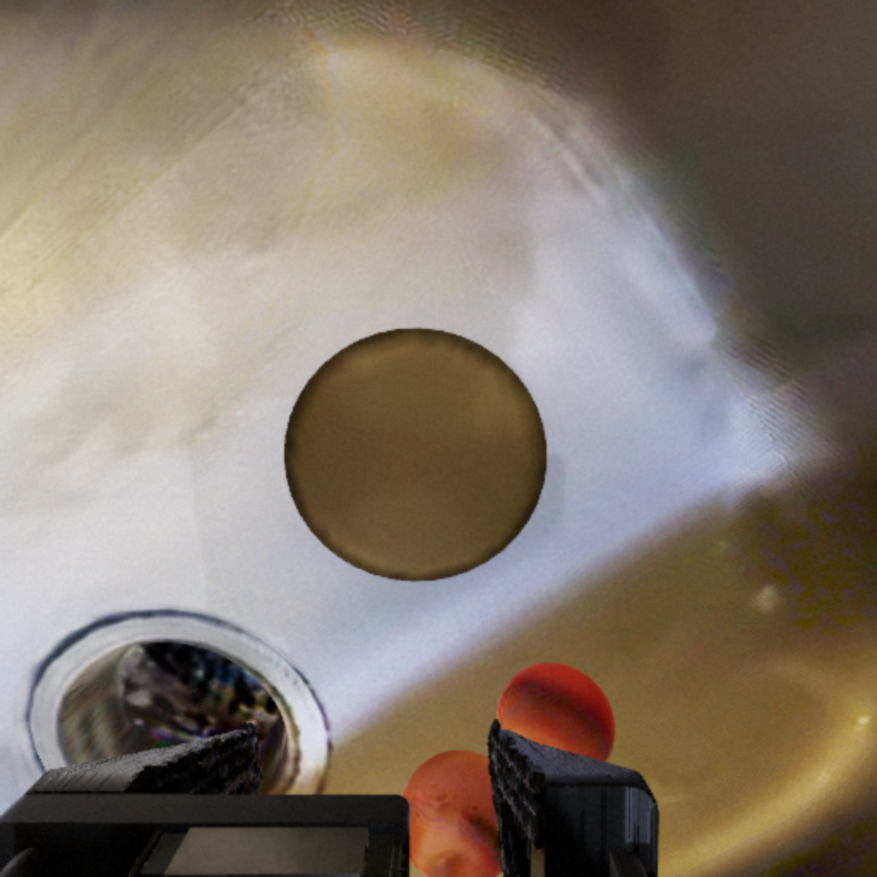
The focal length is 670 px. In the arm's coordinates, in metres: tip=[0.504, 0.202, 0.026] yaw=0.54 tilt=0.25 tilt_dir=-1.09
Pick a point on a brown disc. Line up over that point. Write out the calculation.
Brown disc: pixel (441, 437)
Going straight down, the gripper lands at: (390, 646)
Error right in the picture ≈ 0.018 m
Error up in the picture ≈ 0.085 m
Picture right, in the arm's axes = (cos(yaw), sin(yaw)) = (cos(0.54), sin(0.54)) = (0.858, 0.514)
Picture up, in the arm's axes = (-sin(yaw), cos(yaw)) = (-0.514, 0.858)
Move = error right * picture right + error up * picture up = 0.018 * (0.858, 0.514) + 0.085 * (-0.514, 0.858) = (-0.028, 0.082) m
Target = tip + move = (0.504, 0.202) + (-0.028, 0.082) = (0.476, 0.284) m
Length of the move = sqrt((-0.028)^2 + 0.082^2) = 0.087 m
Lined up already (within 0.02 m)? 0.087 >= 0.02, so no
